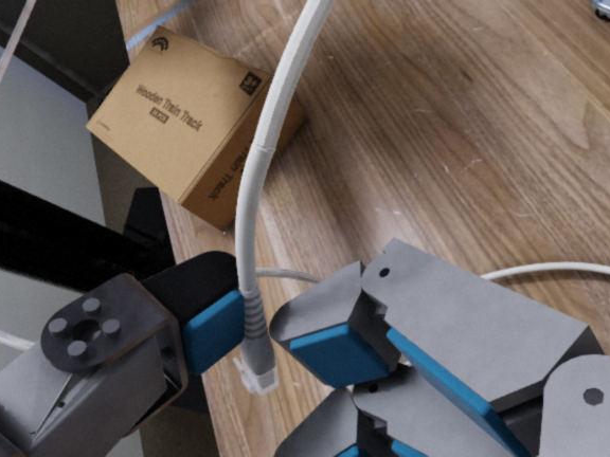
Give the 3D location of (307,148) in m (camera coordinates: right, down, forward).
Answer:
(0.003, -0.078, 0.496)

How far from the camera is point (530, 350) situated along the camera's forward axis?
0.300 feet

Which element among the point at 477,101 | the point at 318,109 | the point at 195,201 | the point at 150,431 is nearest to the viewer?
the point at 477,101

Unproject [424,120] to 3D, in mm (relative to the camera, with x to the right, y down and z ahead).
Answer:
(104, -95, 446)

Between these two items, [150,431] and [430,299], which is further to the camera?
[150,431]

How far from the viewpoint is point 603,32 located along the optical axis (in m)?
0.398

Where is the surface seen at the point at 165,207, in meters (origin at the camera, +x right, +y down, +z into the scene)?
(-0.154, -0.023, 0.561)

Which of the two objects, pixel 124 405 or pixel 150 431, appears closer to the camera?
pixel 124 405

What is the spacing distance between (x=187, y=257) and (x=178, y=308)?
40.4 centimetres

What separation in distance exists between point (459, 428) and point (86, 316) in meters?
0.091

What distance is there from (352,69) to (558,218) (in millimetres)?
245

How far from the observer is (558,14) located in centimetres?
42.1

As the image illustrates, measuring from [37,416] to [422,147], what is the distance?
38.4cm

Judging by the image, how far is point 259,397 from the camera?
0.426 metres

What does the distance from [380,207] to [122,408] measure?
33.9 centimetres

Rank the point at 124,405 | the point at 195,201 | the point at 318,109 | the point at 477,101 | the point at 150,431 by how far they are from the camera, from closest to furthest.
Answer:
the point at 124,405, the point at 477,101, the point at 195,201, the point at 318,109, the point at 150,431

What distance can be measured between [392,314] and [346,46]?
0.452 metres

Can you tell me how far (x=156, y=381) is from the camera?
12.9 centimetres

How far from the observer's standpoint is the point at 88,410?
10.8cm

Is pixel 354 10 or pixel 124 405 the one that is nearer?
pixel 124 405

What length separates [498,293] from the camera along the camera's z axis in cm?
10.4

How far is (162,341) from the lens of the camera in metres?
0.131

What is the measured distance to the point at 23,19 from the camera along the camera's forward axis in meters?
0.202
